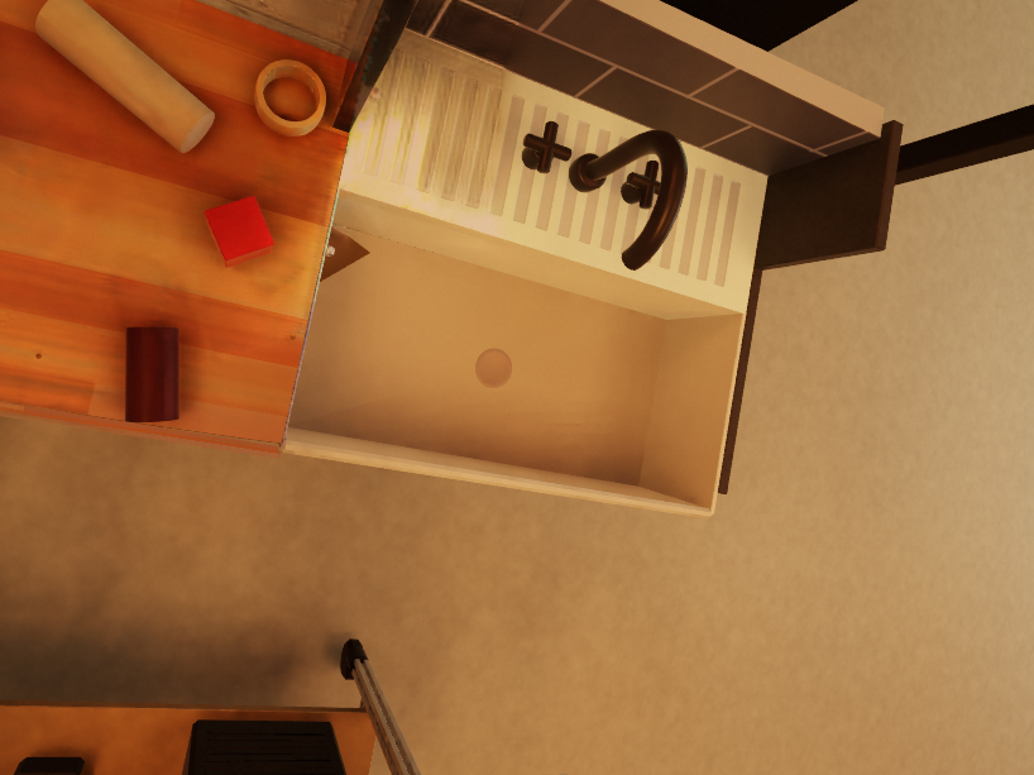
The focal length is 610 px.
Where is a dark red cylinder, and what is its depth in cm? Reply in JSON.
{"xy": [151, 374], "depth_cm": 32.6}
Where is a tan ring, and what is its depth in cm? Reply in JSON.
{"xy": [307, 76], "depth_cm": 37.0}
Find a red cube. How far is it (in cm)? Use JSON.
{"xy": [243, 216], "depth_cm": 33.9}
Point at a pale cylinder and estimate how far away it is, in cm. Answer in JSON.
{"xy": [84, 24], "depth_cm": 31.5}
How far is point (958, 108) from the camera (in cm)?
140.8
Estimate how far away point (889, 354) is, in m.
1.324
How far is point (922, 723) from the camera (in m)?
1.347
